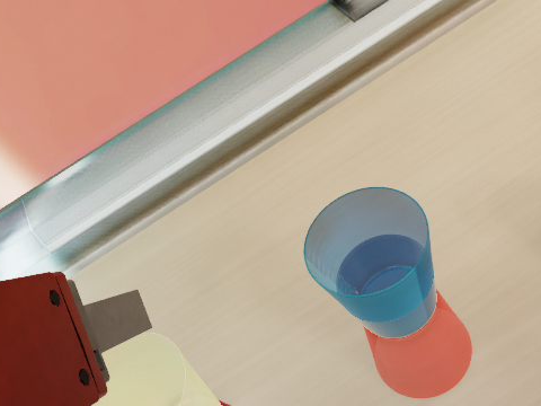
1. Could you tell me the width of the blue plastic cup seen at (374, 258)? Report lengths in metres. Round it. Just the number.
0.10
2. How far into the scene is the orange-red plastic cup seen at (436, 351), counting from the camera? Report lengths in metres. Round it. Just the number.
0.44
